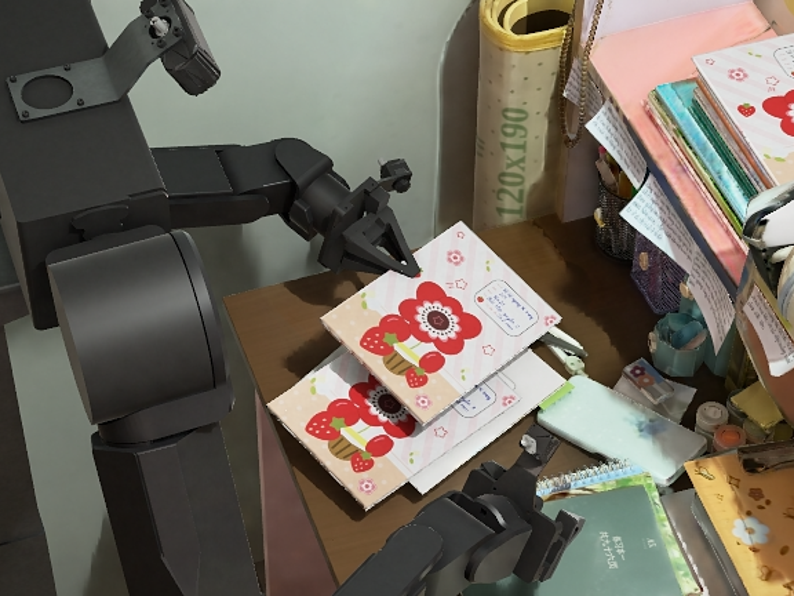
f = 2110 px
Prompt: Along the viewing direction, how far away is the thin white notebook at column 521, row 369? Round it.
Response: 2.3 m

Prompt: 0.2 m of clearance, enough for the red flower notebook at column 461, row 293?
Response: yes

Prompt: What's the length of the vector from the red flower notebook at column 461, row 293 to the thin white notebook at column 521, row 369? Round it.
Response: 0.1 m

